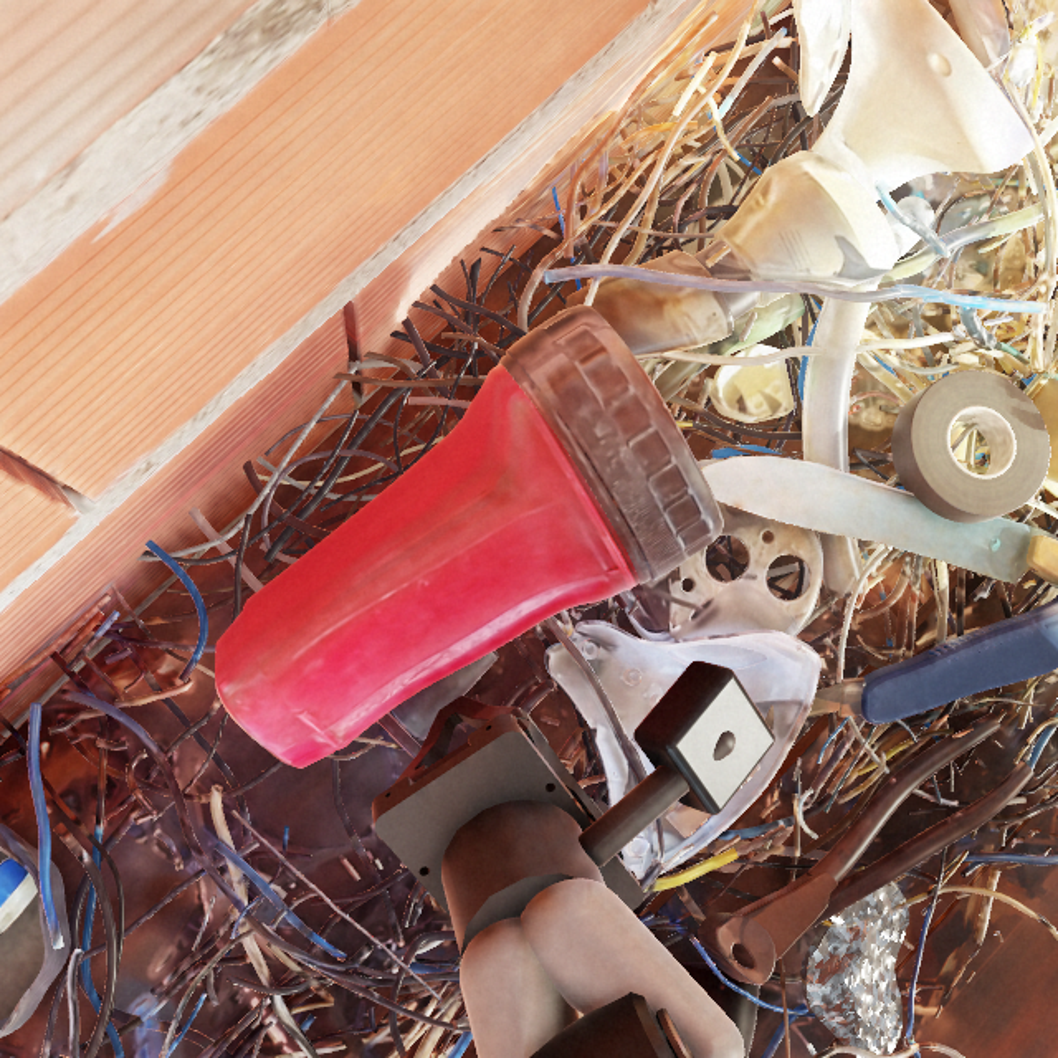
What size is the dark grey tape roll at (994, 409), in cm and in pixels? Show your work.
True span: about 7.6 cm
Opposite edges: (901, 482), (1039, 412)
Apparent span = sqrt((1039 - 901)^2 + (482 - 412)^2) = 155 px
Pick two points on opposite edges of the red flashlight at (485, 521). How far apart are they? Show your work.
True span: about 21.0 cm
Opposite edges: (216, 690), (668, 408)
Apparent span = sqrt((668 - 216)^2 + (690 - 408)^2) = 533 px
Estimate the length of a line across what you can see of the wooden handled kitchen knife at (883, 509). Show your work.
True span: about 2.8 cm
Opposite edges: (875, 542), (890, 486)
Apparent span = sqrt((890 - 875)^2 + (542 - 486)^2) = 58 px
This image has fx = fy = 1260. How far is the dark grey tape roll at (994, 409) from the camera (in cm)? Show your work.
Depth = focal length * true span / apparent span = 1260 * 7.6 / 155 = 61.8 cm
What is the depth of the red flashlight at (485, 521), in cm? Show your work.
Depth = focal length * true span / apparent span = 1260 * 21.0 / 533 = 49.6 cm
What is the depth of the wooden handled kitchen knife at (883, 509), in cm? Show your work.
Depth = focal length * true span / apparent span = 1260 * 2.8 / 58 = 60.8 cm
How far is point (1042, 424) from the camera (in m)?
0.611
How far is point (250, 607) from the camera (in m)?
0.532
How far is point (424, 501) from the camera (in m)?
0.512
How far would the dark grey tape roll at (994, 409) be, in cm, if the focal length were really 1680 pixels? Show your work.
Depth = focal length * true span / apparent span = 1680 * 7.6 / 155 = 82.4 cm
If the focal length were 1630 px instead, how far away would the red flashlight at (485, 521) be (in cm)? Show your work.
Depth = focal length * true span / apparent span = 1630 * 21.0 / 533 = 64.2 cm
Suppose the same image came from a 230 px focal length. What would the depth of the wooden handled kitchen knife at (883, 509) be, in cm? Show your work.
Depth = focal length * true span / apparent span = 230 * 2.8 / 58 = 11.1 cm
